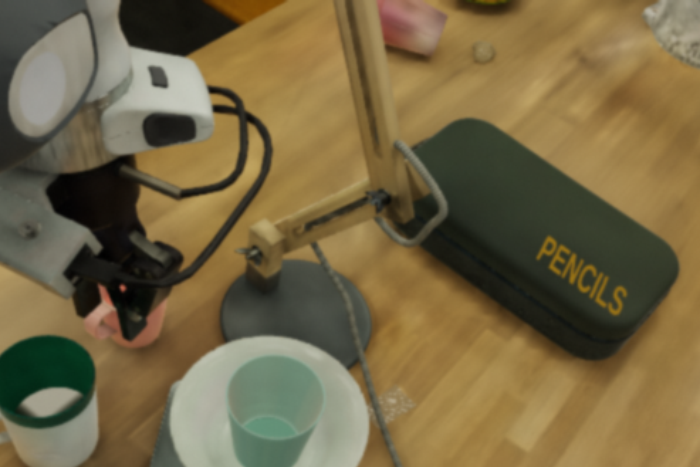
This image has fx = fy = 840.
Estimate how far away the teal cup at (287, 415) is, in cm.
65.0
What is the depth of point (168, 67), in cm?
52.4
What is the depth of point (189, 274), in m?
0.456
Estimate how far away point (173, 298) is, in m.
0.822
